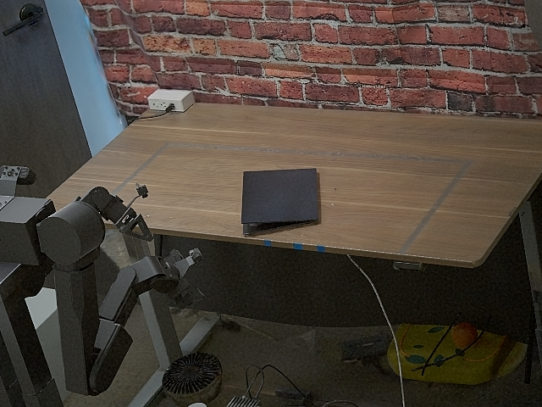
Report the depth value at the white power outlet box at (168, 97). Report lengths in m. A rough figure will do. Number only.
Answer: 5.1
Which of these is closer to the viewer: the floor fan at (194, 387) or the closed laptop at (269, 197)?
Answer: closed laptop
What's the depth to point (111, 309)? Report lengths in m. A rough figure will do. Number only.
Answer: 3.8
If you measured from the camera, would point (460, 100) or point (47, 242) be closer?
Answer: point (47, 242)
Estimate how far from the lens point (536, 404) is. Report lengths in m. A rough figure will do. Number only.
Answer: 4.8
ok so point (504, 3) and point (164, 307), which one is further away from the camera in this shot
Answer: point (164, 307)
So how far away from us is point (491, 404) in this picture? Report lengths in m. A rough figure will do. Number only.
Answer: 4.8
